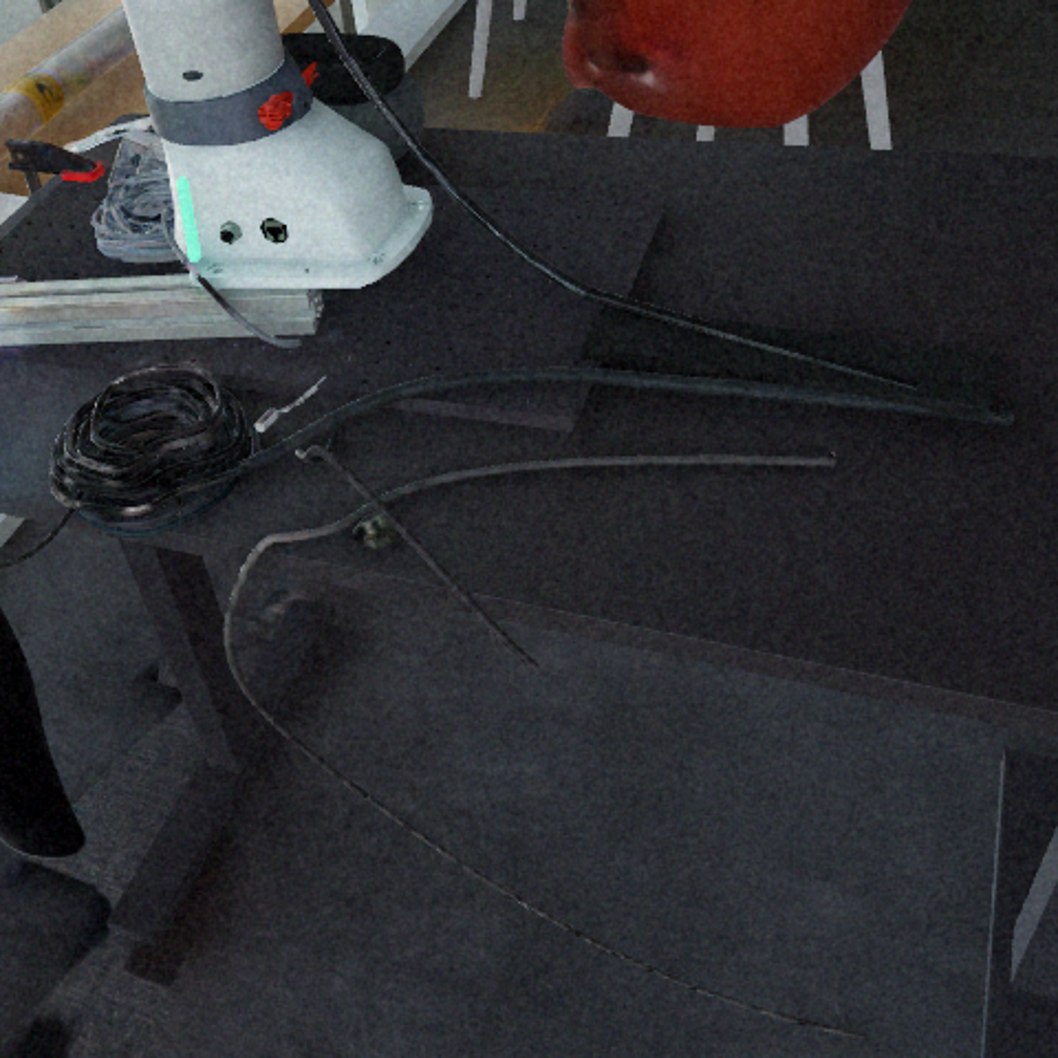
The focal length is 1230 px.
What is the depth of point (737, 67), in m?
1.932
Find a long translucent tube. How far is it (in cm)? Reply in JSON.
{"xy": [34, 95], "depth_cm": 158.3}
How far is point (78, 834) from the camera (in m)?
1.549
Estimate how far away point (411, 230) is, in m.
0.992
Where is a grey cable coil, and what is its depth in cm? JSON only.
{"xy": [117, 219], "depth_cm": 114.6}
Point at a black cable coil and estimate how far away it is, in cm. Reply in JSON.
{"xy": [175, 402], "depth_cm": 97.4}
